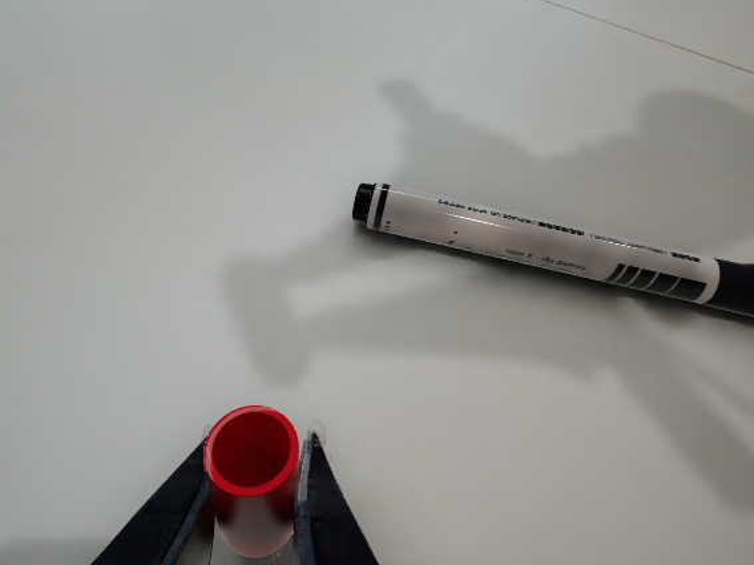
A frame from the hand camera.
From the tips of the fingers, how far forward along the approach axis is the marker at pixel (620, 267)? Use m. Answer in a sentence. I'd say 0.063 m.
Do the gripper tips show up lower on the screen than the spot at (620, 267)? Yes.
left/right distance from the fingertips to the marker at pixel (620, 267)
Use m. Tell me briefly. Roughly 0.102 m right for the marker at pixel (620, 267).
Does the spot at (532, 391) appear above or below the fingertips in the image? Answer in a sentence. In the image, the spot at (532, 391) is above the fingertips.
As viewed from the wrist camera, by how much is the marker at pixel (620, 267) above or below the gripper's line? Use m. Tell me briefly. About 0.008 m up.
